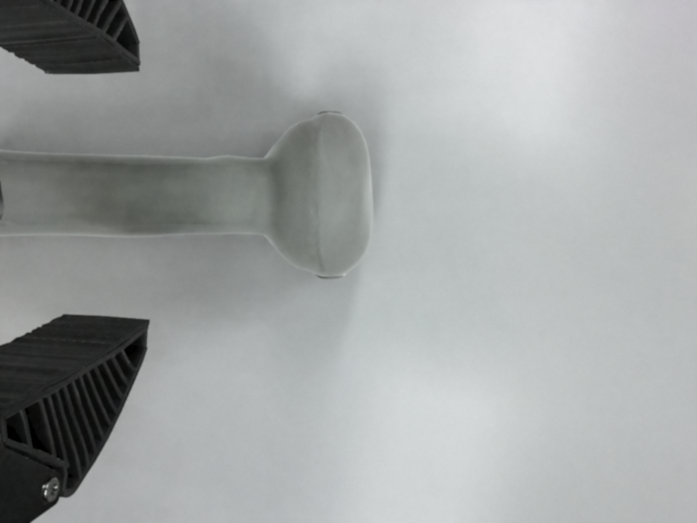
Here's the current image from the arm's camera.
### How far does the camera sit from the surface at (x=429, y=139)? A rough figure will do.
14 inches, roughly.

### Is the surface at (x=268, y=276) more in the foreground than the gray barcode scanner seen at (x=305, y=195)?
No

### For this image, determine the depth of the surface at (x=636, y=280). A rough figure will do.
Somewhere near 17 inches.

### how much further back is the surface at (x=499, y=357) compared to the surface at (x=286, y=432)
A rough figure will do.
My estimate is 2 inches.

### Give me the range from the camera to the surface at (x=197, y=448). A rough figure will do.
Estimated at 13 inches.

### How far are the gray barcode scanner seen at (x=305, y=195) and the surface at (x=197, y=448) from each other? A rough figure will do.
approx 6 inches

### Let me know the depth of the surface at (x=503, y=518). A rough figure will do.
Its depth is about 16 inches.

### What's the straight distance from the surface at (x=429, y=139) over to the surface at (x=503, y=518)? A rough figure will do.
Just about 9 inches.

